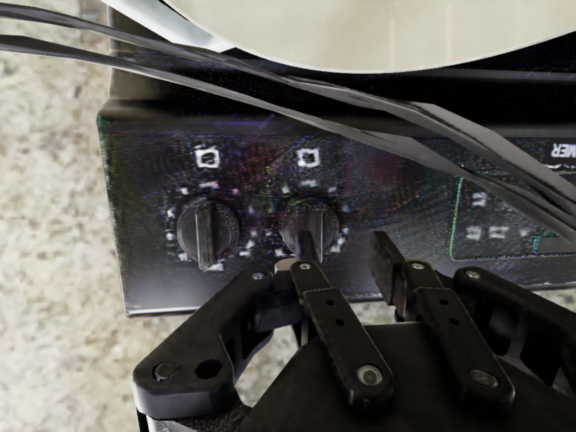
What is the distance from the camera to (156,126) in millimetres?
217

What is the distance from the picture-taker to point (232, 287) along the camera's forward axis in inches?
4.29

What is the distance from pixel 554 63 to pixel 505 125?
11.4cm

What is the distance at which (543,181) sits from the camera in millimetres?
64

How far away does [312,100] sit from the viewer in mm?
252

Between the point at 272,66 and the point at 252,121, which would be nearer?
the point at 252,121

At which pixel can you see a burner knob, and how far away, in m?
(219,226), 0.218 m

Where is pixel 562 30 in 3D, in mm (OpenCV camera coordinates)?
(147, -100, 170)

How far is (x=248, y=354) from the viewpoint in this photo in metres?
0.111

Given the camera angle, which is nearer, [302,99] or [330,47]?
[330,47]

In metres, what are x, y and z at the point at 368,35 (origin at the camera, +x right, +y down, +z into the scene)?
(0.053, -0.118, 0.206)

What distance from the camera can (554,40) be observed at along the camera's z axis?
0.969 ft

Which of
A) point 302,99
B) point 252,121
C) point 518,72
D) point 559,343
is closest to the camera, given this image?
point 559,343

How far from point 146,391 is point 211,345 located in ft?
0.058

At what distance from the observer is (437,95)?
0.271 metres

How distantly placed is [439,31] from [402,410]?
0.718 ft

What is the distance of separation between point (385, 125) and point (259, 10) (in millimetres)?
117

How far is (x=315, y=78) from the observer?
263 mm
